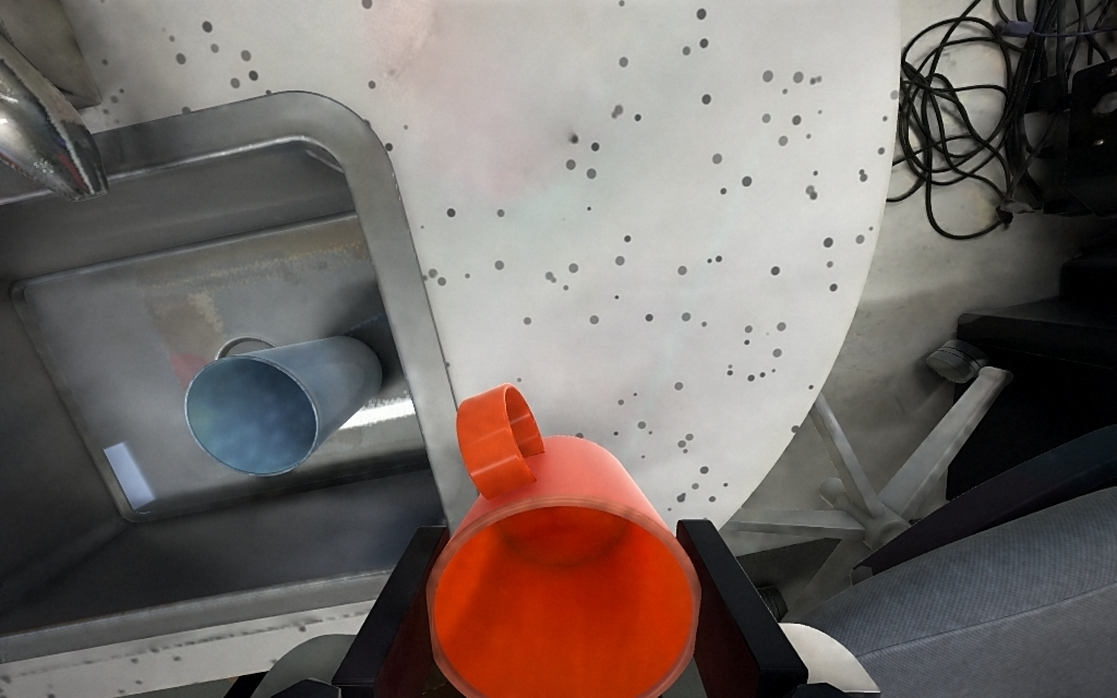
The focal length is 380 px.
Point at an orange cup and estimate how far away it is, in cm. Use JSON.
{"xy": [623, 606], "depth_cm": 10.0}
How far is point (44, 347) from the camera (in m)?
0.199
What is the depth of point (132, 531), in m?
0.213
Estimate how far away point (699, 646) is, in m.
0.076
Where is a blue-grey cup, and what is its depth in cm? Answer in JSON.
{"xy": [243, 401], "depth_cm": 16.3}
